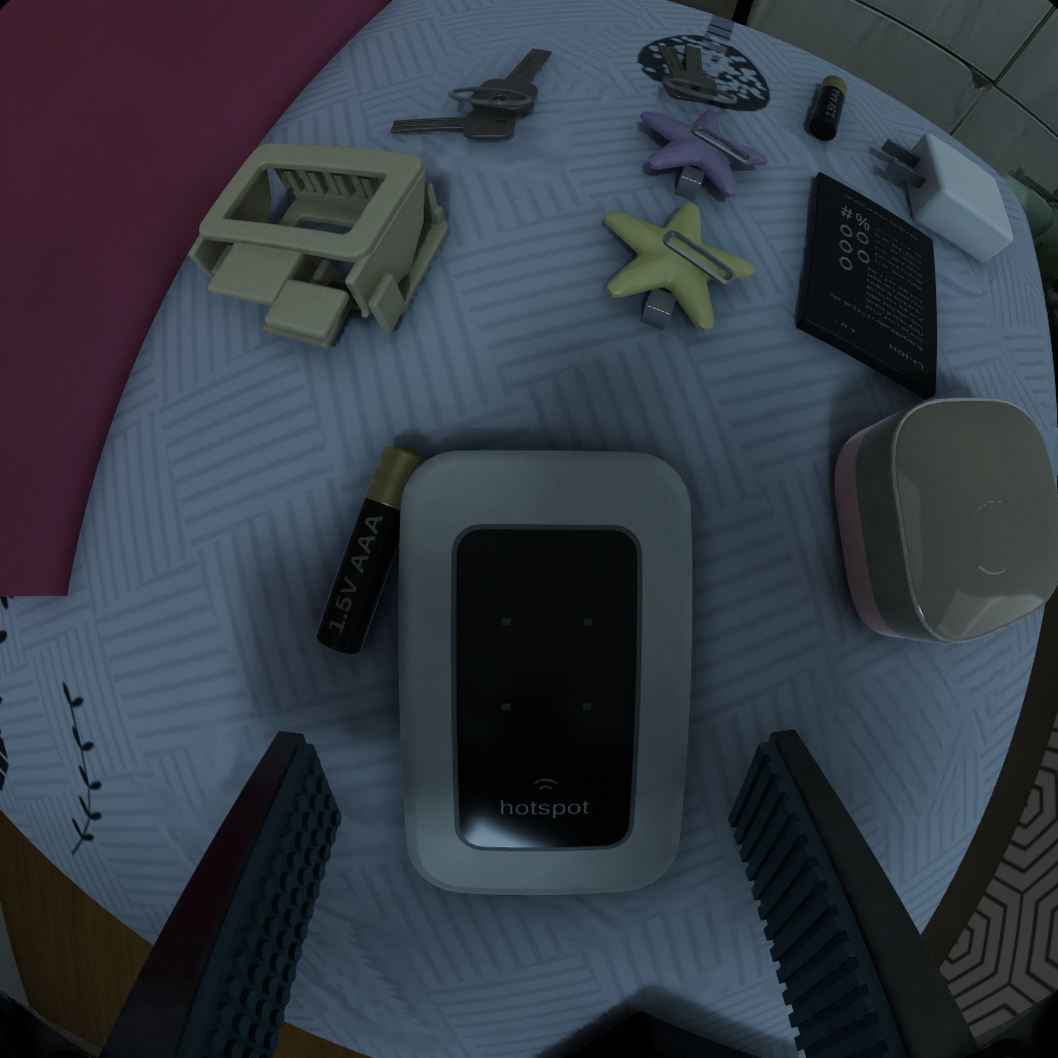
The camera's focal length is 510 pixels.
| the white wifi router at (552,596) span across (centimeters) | 5.5 |
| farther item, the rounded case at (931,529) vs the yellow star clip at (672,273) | yellow star clip |
